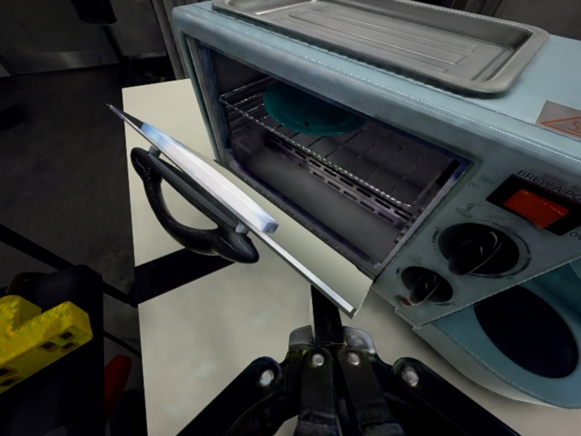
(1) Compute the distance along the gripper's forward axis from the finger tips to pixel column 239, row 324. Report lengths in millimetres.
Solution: 70 millimeters.
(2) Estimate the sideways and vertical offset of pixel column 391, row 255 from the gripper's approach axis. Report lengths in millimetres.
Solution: Right by 71 millimeters / down by 17 millimeters.
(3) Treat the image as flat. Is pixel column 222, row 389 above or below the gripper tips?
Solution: Below.
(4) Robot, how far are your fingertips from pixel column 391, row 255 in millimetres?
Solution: 100 millimeters.
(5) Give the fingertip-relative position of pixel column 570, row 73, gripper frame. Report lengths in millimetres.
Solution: Right by 145 millimeters / up by 113 millimeters / forward by 63 millimeters.
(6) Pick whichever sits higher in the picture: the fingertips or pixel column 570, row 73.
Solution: Pixel column 570, row 73.
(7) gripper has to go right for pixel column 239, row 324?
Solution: No.
